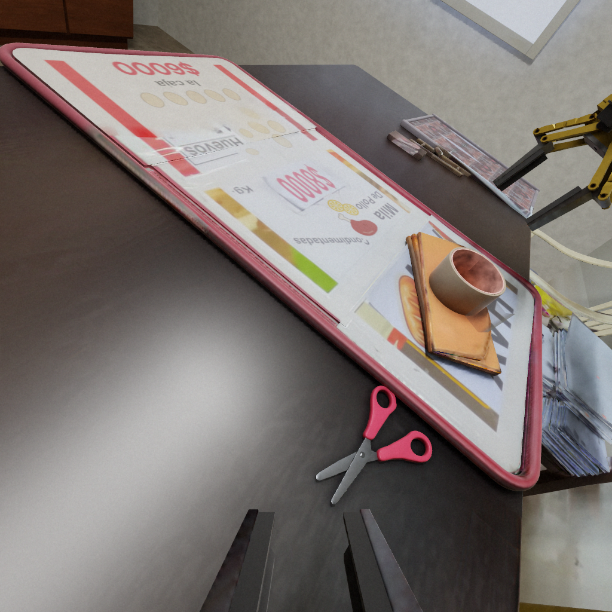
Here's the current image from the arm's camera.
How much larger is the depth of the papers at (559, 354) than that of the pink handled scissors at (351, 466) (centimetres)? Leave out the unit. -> 68.9
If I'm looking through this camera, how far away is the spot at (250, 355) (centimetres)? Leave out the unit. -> 31.4
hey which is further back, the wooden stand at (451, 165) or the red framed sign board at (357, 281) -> wooden stand
